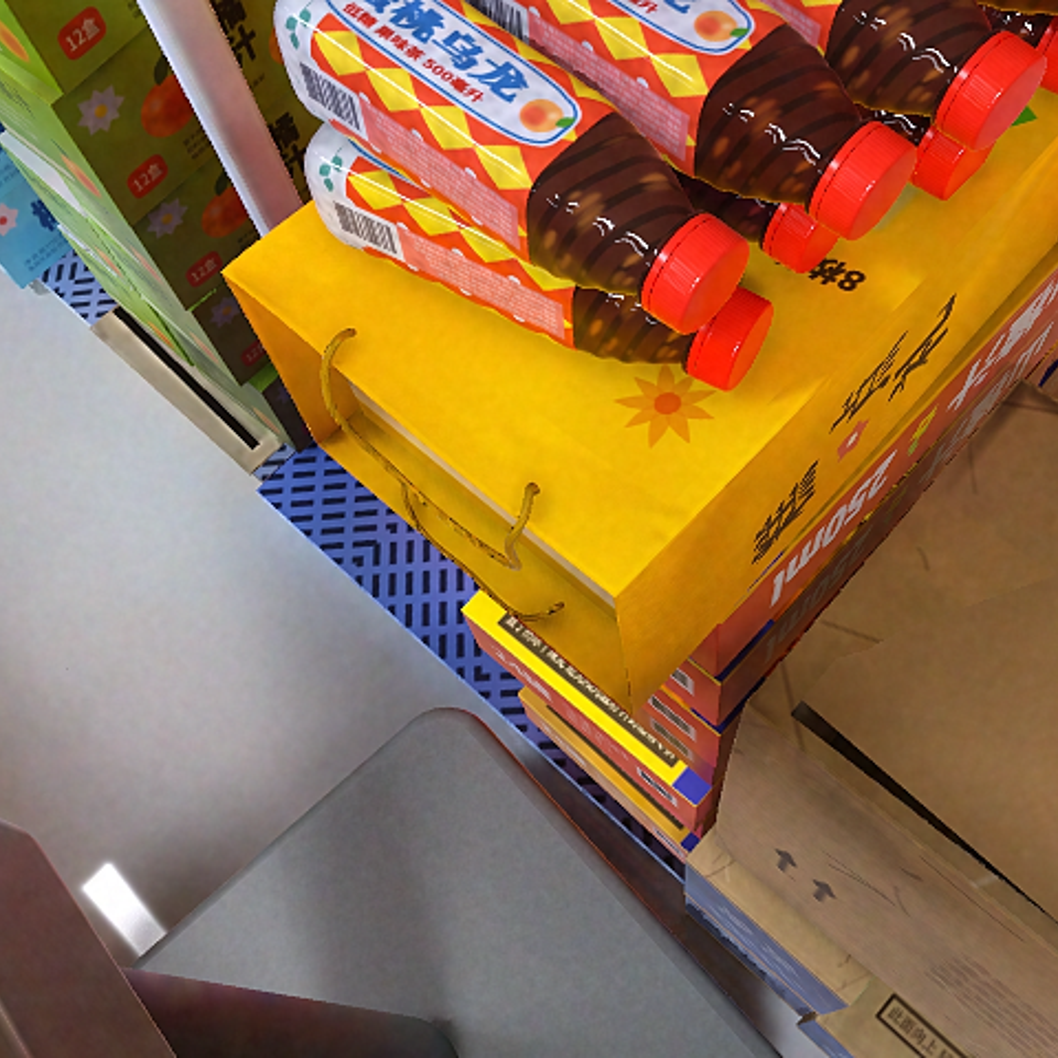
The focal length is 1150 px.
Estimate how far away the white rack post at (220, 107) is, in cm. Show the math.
Actual span ≈ 5.1 cm
Opposite edges: (199, 118), (250, 92)
Span in the image = √((250 − 199)² + (118 − 92)²) = 57 px
Distance from the camera = focal length × actual span / span in the image = 1150 × 5.1 / 57 = 102.9 cm
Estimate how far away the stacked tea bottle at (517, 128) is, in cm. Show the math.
Actual span ≈ 6.4 cm
Opposite edges: (458, 213), (560, 68)
Span in the image = √((560 − 458)² + (213 − 68)²) = 177 px
Distance from the camera = focal length × actual span / span in the image = 1150 × 6.4 / 177 = 41.6 cm
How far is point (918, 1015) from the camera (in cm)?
109.7
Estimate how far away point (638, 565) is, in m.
0.433
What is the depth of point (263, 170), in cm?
105.6
